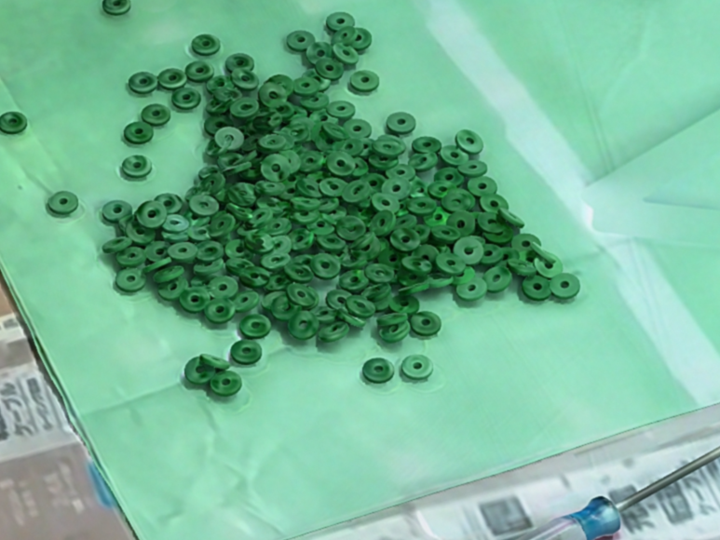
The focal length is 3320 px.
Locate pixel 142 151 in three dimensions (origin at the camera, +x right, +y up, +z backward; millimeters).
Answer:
(-74, 40, -1127)

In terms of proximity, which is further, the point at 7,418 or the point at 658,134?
the point at 658,134

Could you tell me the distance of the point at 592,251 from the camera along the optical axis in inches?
43.15

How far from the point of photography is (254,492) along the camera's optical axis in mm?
1021

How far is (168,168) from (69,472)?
5.42 inches

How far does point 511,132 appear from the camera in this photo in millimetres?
1136

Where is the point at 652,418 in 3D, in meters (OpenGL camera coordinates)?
(0.092, -0.047, -1.045)

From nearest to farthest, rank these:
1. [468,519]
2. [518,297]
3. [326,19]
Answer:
[468,519], [518,297], [326,19]

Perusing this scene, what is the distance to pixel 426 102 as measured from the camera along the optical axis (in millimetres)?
1146

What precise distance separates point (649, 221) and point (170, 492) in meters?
0.196

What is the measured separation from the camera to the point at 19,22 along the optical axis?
1.172m

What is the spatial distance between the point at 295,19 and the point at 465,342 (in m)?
0.166

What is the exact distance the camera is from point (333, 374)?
3.463ft

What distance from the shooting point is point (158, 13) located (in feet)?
3.860

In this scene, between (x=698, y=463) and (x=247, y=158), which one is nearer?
(x=698, y=463)

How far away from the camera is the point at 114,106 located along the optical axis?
1.142 m

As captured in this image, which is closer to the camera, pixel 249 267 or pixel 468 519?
pixel 468 519

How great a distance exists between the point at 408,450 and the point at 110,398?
0.314 feet

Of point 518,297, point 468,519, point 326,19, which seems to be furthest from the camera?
point 326,19

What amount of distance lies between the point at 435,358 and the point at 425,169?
8.3 centimetres

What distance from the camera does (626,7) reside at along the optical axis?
118.2cm

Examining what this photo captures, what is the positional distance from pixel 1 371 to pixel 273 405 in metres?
0.088

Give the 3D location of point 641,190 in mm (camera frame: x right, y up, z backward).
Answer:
(94, 27, -1117)
